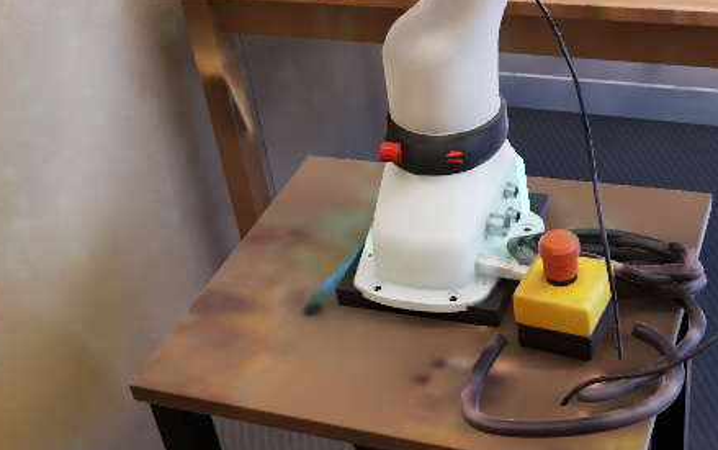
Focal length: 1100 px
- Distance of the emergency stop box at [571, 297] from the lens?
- 983 mm, roughly.
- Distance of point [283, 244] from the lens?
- 1233 mm, roughly.
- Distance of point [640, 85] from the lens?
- 2413 mm, roughly.
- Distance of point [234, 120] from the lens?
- 1620 mm, roughly.
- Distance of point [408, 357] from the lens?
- 1048 mm, roughly.
